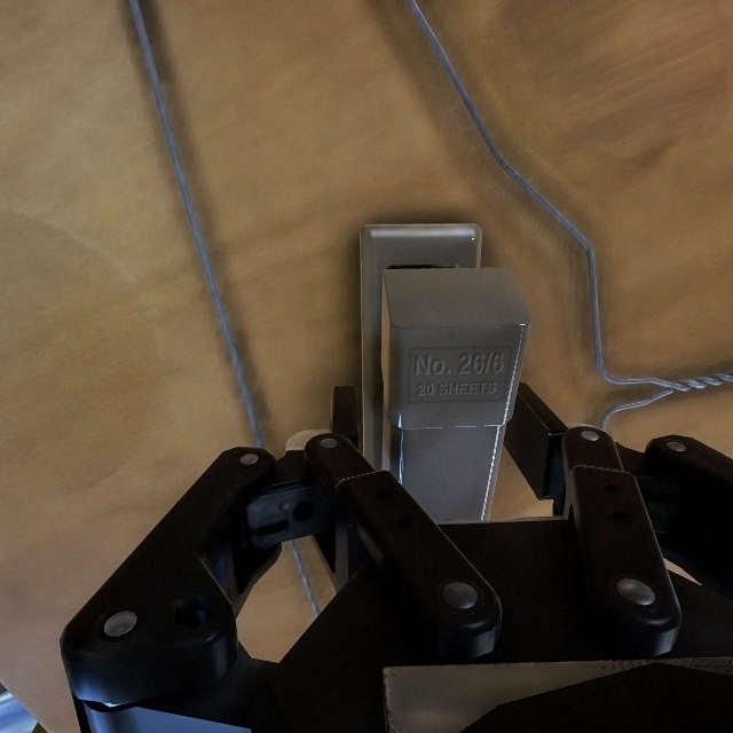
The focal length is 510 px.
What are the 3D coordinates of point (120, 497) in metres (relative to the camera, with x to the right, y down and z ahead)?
(-0.092, 0.049, 0.190)

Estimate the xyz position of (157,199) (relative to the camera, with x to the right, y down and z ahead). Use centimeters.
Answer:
(-6.5, -5.2, 15.7)

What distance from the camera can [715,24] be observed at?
0.498 ft

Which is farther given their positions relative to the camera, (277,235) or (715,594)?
(277,235)

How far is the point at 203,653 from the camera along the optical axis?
0.07m

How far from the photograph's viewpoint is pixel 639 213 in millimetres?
169

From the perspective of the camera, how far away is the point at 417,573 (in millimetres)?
76

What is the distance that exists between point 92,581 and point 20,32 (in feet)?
0.62

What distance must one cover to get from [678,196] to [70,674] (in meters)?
0.20

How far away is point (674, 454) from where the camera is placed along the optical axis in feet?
0.39

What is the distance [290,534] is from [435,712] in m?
0.07

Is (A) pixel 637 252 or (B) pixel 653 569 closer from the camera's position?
(B) pixel 653 569

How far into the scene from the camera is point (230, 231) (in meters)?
0.16

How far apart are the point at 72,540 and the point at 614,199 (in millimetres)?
231

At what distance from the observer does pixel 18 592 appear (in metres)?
0.20

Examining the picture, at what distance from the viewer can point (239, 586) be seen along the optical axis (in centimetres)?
10.9

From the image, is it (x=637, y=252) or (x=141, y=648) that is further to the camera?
(x=637, y=252)
